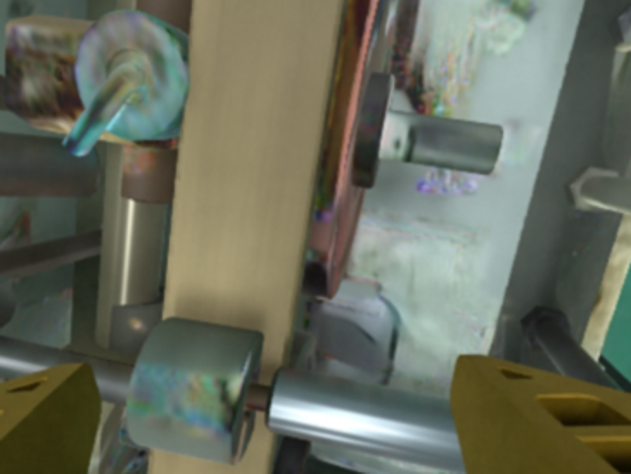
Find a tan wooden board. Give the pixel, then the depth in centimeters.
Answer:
(229, 227), 17.8 centimeters

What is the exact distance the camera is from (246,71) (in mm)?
167

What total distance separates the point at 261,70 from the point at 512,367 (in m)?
0.130

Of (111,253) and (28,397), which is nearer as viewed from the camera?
(28,397)

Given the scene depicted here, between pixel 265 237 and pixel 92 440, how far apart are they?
0.325ft

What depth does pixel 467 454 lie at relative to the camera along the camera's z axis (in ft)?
0.298

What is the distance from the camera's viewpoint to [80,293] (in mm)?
508

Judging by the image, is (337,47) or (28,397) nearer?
(28,397)

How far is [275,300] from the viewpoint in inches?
7.07

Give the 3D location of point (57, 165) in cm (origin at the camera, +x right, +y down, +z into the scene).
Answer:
(-10.1, -2.8, 17.2)

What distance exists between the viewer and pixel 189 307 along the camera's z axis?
0.614ft

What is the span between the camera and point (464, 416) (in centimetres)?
9.3

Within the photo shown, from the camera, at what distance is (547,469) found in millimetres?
62

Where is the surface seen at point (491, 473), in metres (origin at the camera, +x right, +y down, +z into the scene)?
(0.031, 0.042, 0.079)

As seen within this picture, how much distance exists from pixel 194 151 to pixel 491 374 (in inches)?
5.33

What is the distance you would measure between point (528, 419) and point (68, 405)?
78 mm

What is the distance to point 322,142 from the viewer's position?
171 mm

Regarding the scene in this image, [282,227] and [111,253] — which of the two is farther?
[111,253]
